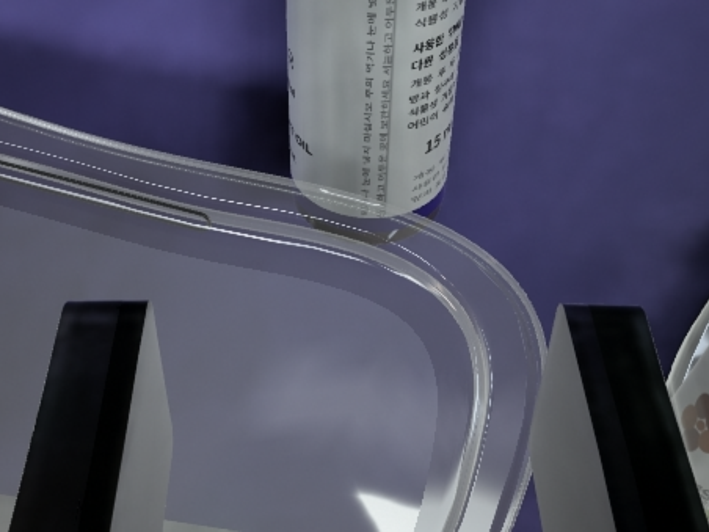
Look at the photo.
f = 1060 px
Compared with the jaws, the point at [498, 58] is off to the right.
In the left-right direction, the point at [308, 146] is displaced from the claw by 0.005 metres left.
To grasp the point at [187, 115], the jaws have to slide left.
